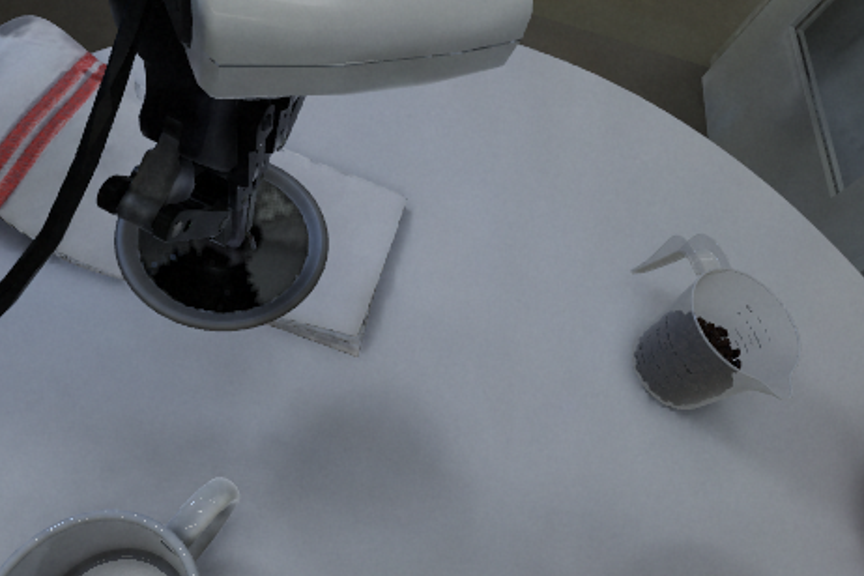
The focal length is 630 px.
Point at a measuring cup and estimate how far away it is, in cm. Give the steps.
Pixel: (683, 371)
Endpoints: (714, 239), (717, 399)
Apparent size = √((717 − 714)² + (399 − 239)²) = 160 px
Real size ≈ 11.3 cm
Distance from the camera = focal length × real size ÷ apparent size = 630 × 11.3 ÷ 160 = 44.5 cm
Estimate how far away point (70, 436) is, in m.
0.357
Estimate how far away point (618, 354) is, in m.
0.488
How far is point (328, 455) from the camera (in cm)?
39.0
